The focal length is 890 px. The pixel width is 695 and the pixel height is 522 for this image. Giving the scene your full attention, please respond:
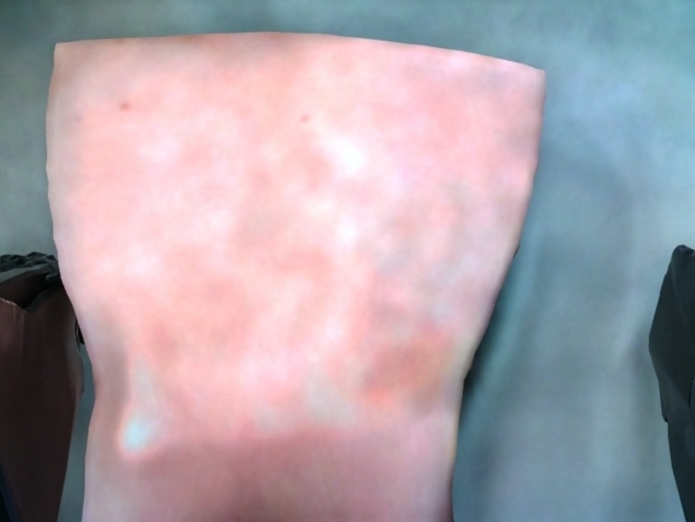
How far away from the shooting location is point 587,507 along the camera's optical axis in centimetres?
11.8

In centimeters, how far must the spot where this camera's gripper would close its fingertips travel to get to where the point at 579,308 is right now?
3.1

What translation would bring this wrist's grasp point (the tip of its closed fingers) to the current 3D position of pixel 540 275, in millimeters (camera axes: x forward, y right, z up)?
(11, 24, 2)

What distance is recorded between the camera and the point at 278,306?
9.5 cm

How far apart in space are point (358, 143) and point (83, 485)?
0.060m

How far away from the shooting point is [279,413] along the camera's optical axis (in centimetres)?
9.4

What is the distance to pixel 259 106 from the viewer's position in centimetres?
9.8

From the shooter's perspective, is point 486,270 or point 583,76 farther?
point 583,76

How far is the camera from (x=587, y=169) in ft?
0.400

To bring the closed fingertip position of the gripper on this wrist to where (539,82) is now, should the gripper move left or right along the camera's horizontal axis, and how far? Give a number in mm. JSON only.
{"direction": "right", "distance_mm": 19}

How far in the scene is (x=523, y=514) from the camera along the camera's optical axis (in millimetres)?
118

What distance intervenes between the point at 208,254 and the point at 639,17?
70 millimetres

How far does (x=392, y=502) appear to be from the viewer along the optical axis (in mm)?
92

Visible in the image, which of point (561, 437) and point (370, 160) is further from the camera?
point (561, 437)

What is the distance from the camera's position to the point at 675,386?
100 millimetres

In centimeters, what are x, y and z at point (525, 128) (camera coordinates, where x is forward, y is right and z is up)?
(9.6, 1.9, 1.4)

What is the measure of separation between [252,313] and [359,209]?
16 mm

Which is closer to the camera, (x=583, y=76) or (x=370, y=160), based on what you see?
(x=370, y=160)

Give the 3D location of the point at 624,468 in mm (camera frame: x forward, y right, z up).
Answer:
(118, 37, -28)

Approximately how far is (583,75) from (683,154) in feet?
0.058

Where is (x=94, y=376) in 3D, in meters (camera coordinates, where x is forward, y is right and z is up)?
(0.096, -0.027, -0.012)

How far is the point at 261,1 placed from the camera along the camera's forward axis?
12.5 centimetres

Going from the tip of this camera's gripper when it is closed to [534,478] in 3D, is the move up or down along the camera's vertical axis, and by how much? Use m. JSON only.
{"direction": "down", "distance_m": 0.025}

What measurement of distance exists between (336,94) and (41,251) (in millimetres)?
50
